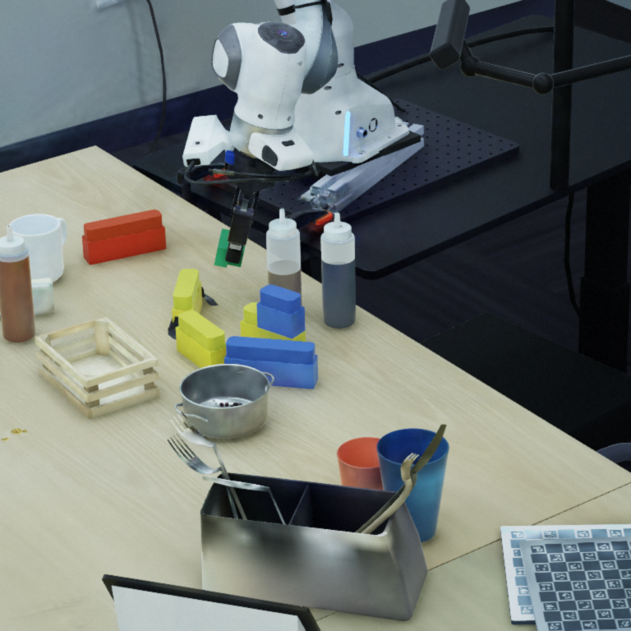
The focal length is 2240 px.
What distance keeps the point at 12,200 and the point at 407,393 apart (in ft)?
2.989

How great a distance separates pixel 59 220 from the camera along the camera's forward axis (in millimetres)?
3393

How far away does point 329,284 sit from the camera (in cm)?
321.9

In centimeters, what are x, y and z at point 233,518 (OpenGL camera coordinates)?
(-10.0, -24.7, -273.1)

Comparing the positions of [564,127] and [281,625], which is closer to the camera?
[281,625]

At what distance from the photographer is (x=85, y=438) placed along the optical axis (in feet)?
9.820

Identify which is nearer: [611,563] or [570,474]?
[611,563]

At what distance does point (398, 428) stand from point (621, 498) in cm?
33.2

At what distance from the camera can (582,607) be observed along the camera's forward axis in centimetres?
260.0

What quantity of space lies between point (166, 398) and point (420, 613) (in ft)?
2.014

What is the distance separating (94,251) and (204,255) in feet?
0.560

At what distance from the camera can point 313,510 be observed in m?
2.698

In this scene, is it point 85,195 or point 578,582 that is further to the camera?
point 85,195

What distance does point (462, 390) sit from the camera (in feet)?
10.117

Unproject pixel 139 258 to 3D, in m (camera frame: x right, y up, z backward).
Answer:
(-0.273, 0.089, -3.475)

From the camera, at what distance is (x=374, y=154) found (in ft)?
12.022

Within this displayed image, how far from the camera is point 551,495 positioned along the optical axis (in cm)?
283.9
